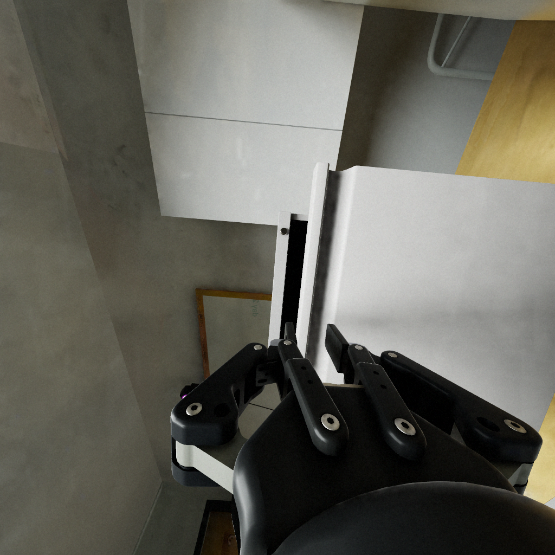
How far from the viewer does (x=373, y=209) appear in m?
0.17

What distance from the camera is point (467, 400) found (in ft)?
0.26

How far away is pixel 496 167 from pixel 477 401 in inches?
35.20

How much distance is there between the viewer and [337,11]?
580mm

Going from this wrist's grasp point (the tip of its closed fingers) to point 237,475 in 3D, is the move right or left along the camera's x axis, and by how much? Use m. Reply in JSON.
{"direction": "left", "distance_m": 0.039}

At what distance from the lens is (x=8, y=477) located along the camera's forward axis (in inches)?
35.67

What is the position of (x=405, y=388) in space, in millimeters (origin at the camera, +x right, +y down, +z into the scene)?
(75, 66, 109)

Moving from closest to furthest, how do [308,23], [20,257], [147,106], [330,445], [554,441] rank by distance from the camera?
[330,445]
[554,441]
[308,23]
[147,106]
[20,257]

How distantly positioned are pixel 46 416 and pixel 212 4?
2.04m

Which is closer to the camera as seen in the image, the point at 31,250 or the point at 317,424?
the point at 317,424

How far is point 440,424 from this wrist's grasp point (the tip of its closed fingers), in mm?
93

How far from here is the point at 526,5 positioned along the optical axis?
0.32 metres

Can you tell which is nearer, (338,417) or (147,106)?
(338,417)

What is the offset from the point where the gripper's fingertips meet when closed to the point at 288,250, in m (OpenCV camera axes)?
(0.028, -0.183, 0.756)

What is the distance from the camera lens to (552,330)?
19.5cm

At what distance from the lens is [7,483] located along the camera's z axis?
0.91 metres

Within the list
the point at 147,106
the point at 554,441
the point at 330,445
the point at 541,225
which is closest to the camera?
the point at 330,445

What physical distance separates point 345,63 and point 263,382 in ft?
3.20

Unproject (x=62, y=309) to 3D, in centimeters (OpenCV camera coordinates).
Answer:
(-126.1, 18.9, 107.7)

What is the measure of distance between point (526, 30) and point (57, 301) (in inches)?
87.56

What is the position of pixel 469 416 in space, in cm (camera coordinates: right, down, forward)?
(7.5, 5.4, 7.2)

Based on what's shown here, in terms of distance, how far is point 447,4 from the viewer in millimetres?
395

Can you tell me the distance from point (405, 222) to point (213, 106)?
2.766ft

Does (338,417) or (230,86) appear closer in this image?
(338,417)

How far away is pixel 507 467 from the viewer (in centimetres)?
6.3

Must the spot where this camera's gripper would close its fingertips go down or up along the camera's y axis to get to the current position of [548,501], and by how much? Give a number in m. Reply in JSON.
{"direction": "down", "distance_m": 0.476}

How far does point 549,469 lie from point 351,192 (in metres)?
0.82
